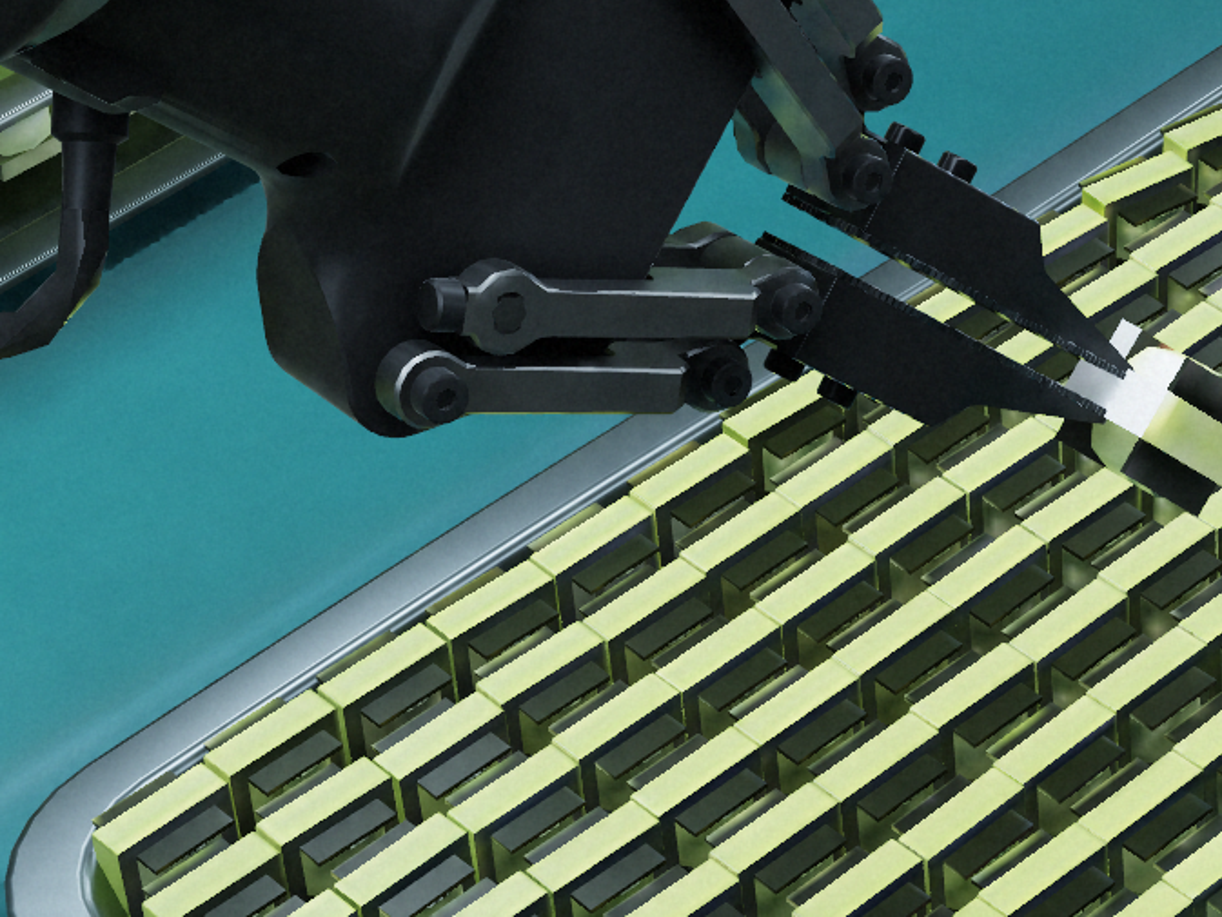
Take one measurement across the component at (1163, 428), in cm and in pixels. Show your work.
Actual size ~ 1.9 cm
Opposite edges: (1132, 482), (1201, 363)
Size in the image = sqrt((1201 - 1132)**2 + (482 - 363)**2) = 138 px
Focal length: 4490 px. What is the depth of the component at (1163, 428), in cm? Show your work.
Depth = focal length * actual size / size in the image = 4490 * 1.9 / 138 = 61.8 cm
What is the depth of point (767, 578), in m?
0.844
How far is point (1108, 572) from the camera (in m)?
0.839
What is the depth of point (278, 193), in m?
0.544
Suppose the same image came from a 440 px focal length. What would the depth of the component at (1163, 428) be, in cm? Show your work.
Depth = focal length * actual size / size in the image = 440 * 1.9 / 138 = 6.1 cm
